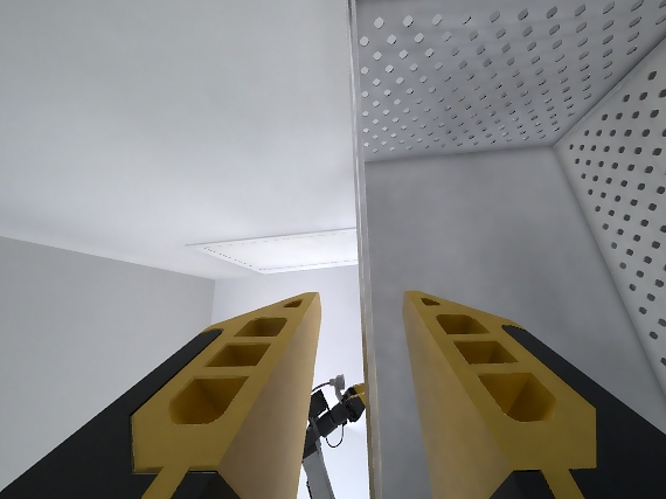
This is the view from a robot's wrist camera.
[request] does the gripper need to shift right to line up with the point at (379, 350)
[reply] Yep.
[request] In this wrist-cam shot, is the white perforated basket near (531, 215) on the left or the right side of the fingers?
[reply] That's right.
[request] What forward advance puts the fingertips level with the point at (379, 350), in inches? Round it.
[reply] Something like 4in.
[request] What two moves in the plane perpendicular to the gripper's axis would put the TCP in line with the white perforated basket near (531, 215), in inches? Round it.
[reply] Go 9in right and 3in down.
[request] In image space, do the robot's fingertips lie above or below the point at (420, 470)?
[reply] The robot's fingertips appear above the point at (420, 470) in the image.
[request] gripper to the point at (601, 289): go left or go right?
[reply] For the point at (601, 289), it's right.
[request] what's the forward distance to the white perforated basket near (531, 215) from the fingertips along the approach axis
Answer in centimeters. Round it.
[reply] The white perforated basket near (531, 215): 22cm.
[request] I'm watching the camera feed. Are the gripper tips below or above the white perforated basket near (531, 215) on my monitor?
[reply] In the photo, the gripper tips are below the white perforated basket near (531, 215).
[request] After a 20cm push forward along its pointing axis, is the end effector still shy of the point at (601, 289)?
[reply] Nope.
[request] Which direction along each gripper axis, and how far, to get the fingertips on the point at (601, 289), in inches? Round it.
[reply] Go 12in right, 5in down and 6in forward.
